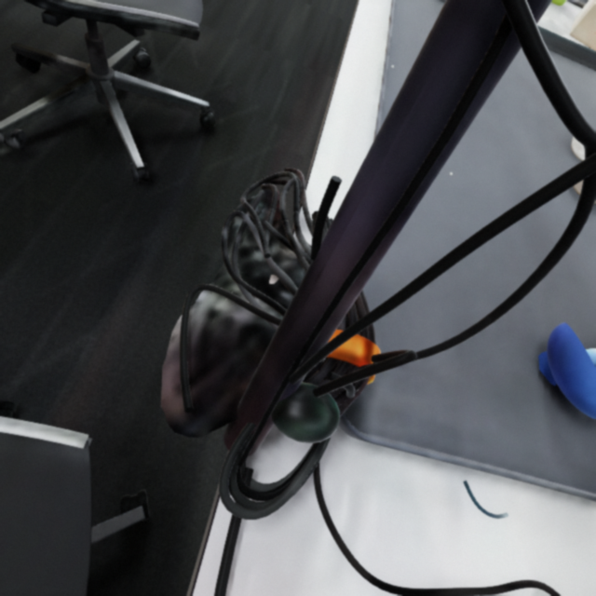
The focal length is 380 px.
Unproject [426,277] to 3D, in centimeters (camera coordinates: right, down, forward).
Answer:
(4.0, -0.6, 11.6)

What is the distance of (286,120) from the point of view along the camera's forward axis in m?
1.600

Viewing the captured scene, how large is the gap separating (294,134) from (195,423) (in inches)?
60.89

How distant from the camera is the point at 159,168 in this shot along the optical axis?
1298mm

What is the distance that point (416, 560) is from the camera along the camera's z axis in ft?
0.785

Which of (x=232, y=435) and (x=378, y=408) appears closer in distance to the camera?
(x=232, y=435)

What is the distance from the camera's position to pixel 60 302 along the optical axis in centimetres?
99.9

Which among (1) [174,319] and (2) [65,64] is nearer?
(1) [174,319]

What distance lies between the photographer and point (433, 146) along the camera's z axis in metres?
0.110

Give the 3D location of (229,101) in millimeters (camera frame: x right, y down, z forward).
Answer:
(-284, -812, 1558)

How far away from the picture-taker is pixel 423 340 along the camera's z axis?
1.042ft

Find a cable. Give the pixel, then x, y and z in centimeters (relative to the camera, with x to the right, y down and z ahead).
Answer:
[562, 105], at (6.7, -4.8, 9.5)

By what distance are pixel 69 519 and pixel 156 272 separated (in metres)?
0.758

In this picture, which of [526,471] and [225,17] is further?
[225,17]

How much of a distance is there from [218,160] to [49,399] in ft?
3.097

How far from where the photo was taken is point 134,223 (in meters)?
1.169

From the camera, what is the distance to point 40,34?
1446 millimetres

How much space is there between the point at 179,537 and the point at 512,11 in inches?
39.50
